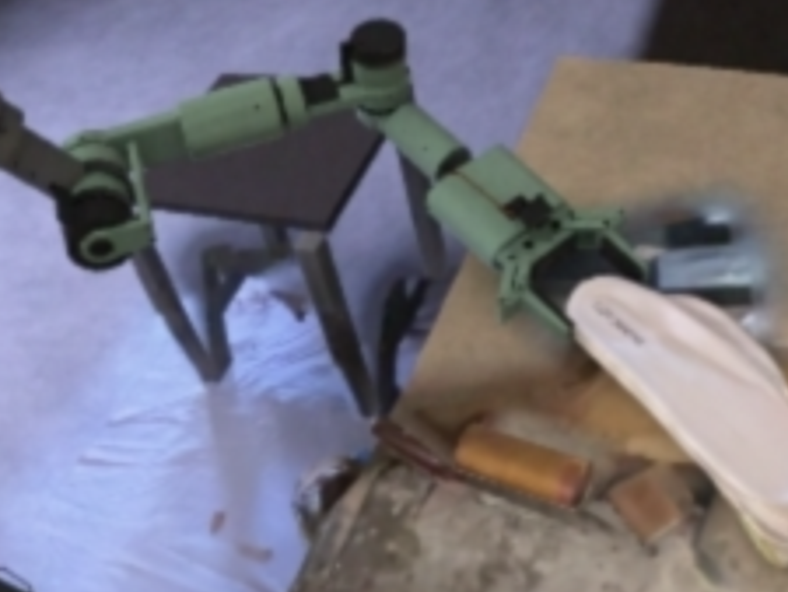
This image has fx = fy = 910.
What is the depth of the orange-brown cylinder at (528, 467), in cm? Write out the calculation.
Physical span ~ 11.2 cm
Endpoints: (458, 444), (591, 488)
Span in pixels = sqrt((591 - 458)**2 + (488 - 444)**2) = 140 px
Distance = focal length * physical span / span in pixels = 910 * 11.2 / 140 = 72.8 cm
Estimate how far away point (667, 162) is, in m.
0.948
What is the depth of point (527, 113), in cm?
211.4
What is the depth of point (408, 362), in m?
1.687
